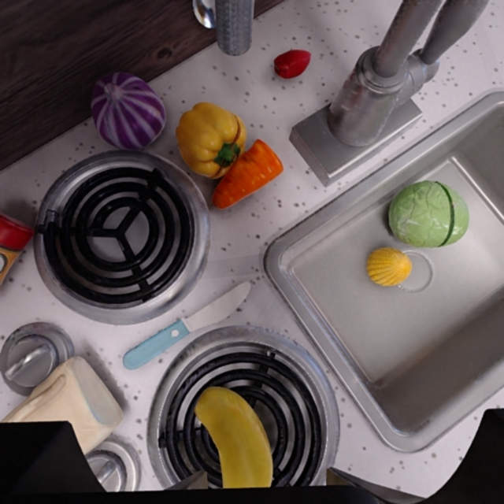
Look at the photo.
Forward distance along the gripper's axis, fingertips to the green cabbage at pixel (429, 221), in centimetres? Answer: 15.6 centimetres.
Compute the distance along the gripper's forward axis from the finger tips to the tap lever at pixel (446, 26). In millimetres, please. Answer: 109 millimetres.
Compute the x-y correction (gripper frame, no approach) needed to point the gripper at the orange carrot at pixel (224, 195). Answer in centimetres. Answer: 2.6 centimetres left, then 10.7 centimetres up.
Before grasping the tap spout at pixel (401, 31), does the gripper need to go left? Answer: No.
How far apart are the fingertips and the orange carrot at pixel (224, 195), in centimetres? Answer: 17.2 centimetres.
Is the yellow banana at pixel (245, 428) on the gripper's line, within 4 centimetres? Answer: Yes.
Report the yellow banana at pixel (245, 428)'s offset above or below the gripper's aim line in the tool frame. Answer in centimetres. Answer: 2.0 centimetres down.
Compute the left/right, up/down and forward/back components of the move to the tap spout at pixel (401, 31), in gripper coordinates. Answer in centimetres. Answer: 6.8 centimetres right, then 19.2 centimetres up, then 7.5 centimetres forward.
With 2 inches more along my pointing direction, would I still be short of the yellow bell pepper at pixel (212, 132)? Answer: Yes.
